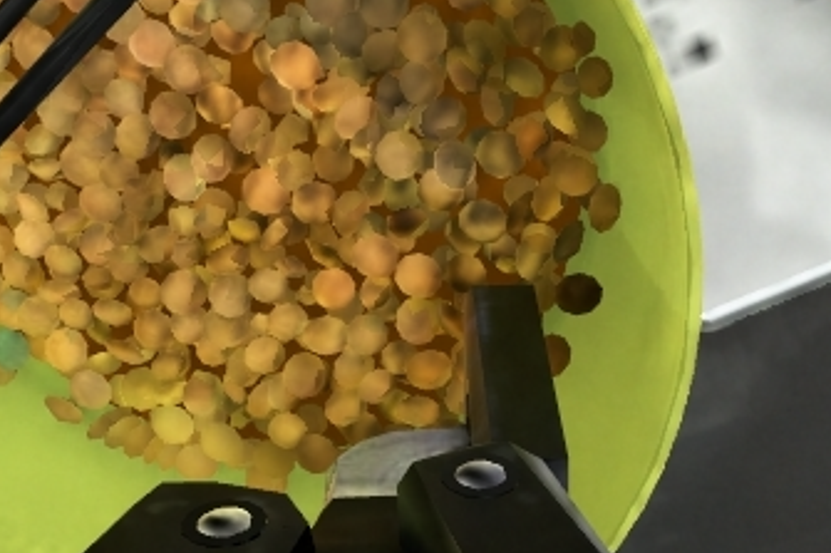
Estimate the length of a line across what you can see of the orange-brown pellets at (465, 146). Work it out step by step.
True size ≈ 3.1 cm
Endpoints: (352, 155), (607, 136)
Size in pixels = sqrt((607 - 352)^2 + (155 - 136)^2) = 256 px
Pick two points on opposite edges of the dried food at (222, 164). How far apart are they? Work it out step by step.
True size ≈ 3.3 cm
Endpoints: (104, 91), (334, 234)
Size in pixels = sqrt((334 - 104)^2 + (234 - 91)^2) = 271 px
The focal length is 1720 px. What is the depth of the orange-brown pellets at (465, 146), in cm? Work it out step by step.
Distance from the camera = focal length * true size / size in pixels = 1720 * 3.1 / 256 = 20.8 cm
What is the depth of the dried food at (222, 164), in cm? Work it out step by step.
Distance from the camera = focal length * true size / size in pixels = 1720 * 3.3 / 271 = 20.9 cm
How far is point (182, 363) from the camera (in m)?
0.227
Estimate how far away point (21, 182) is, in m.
0.222
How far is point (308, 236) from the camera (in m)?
0.219
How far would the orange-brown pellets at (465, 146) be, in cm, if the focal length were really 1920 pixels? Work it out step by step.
Distance from the camera = focal length * true size / size in pixels = 1920 * 3.1 / 256 = 23.2 cm
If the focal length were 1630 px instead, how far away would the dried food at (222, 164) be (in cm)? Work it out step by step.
Distance from the camera = focal length * true size / size in pixels = 1630 * 3.3 / 271 = 19.8 cm
